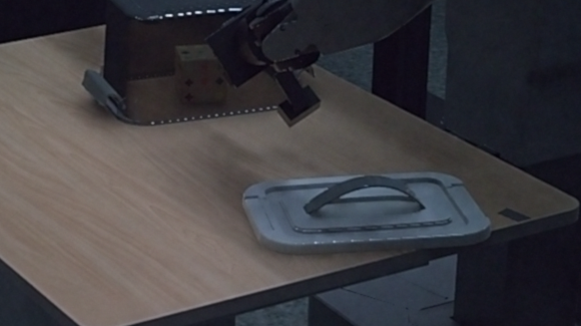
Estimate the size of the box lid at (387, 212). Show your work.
True size ≈ 24.2 cm
Edges: (249, 220), (478, 207)
Apparent size = √((478 - 249)² + (220 - 207)²) = 229 px
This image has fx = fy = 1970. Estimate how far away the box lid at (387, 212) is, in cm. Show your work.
Depth = focal length × true size / apparent size = 1970 × 24.2 / 229 = 208.2 cm
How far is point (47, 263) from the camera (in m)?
1.979
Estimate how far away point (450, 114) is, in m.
2.516
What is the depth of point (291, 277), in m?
1.940
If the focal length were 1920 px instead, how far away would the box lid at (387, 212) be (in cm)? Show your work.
Depth = focal length × true size / apparent size = 1920 × 24.2 / 229 = 202.9 cm
